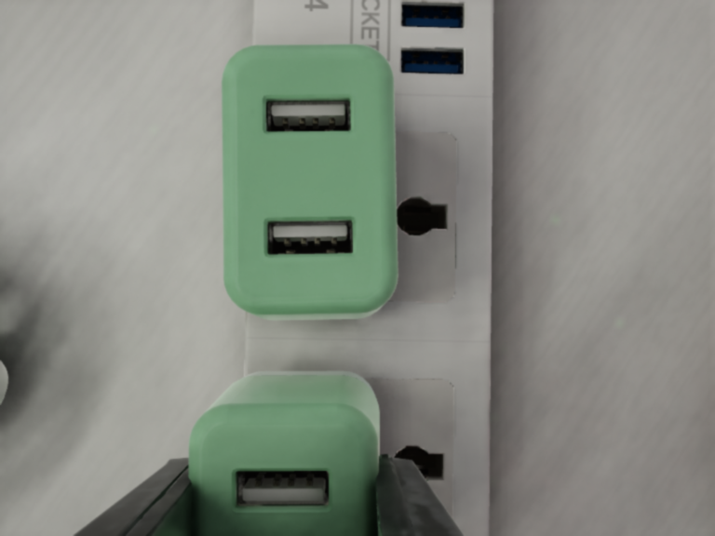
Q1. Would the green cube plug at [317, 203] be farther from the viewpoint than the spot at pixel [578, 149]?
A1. Nope.

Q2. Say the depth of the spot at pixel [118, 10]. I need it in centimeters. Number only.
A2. 20.3

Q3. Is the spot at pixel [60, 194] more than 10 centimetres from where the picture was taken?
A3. Yep.

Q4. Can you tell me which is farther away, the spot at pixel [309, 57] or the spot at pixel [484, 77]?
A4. spot at pixel [484, 77]

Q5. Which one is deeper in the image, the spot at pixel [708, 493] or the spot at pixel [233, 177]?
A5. spot at pixel [708, 493]

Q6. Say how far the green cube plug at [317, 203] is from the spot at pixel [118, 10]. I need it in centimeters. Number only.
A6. 10.8

